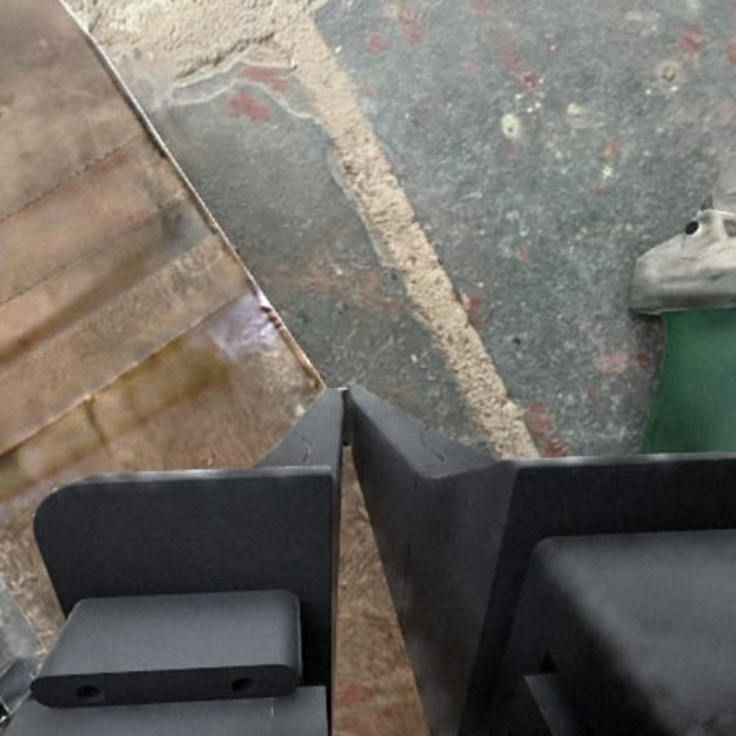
How far off is point (x=217, y=395) from whoever took this picture? Answer in a sentence. Point (x=217, y=395) appears at a camera distance of 13.2 centimetres.
does the camera sit more than 6 centimetres from point (x=410, y=423) Yes.
Tell me how far into the scene point (x=422, y=460) sits, measured from the camera. Answer in a sentence. The z-distance from the camera to point (x=422, y=460) is 6.4 centimetres.
